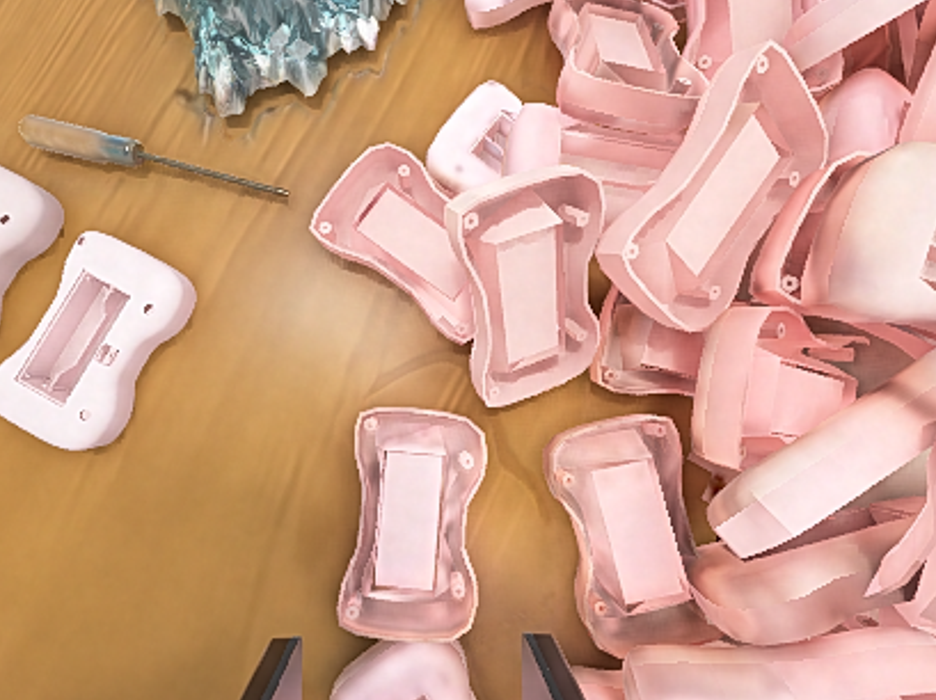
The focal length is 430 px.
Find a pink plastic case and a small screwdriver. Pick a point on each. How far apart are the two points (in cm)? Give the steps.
Pink plastic case: at (83, 410), depth ≈ 17.1 cm
Small screwdriver: at (51, 138), depth ≈ 18.7 cm
Offset in the image plane ≈ 11.8 cm
Depth offset = 18.7 - 17.1 = 1.6 cm
Total distance = √(offset in the image plane² + depth offset²) = √(11.8² + 1.6²) = 11.9 cm
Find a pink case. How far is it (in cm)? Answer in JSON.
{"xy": [527, 248], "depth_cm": 14.5}
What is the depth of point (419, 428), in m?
0.18
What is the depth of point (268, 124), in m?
0.20
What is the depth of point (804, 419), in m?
0.15
